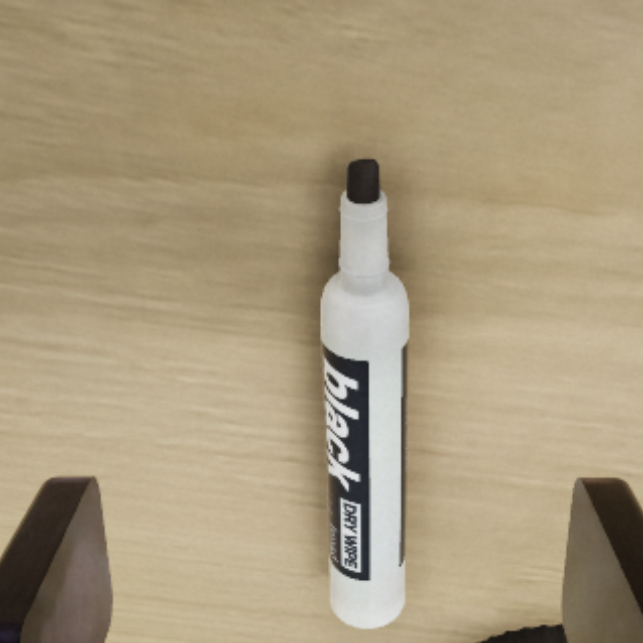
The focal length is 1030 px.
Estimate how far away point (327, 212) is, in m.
0.19
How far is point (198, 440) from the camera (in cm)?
23.0
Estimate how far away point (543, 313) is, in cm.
20.4
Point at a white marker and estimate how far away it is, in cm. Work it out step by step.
Location: (375, 402)
Opposite edges: (323, 394), (408, 394)
Span in pixels = 408 - 323 = 85 px
Physical span ~ 1.7 cm
Depth = focal length * physical span / span in pixels = 1030 * 1.7 / 85 = 20.6 cm
